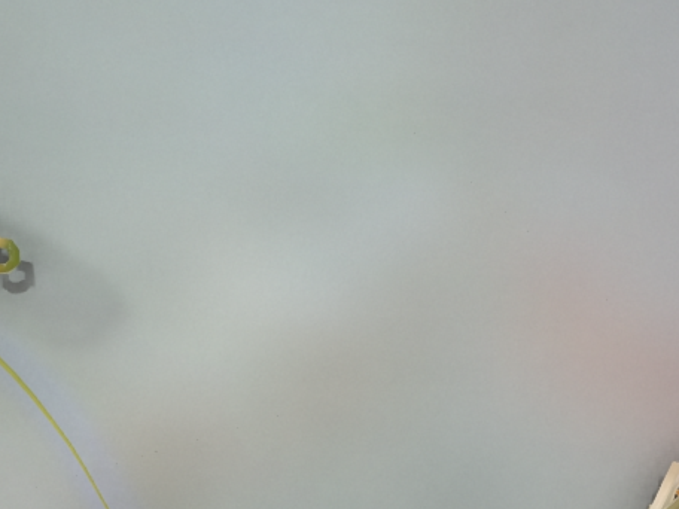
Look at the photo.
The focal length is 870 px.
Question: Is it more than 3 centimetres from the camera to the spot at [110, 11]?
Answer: Yes

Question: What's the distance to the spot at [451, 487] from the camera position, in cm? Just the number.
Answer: 8.9

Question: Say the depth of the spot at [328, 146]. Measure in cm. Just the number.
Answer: 8.4

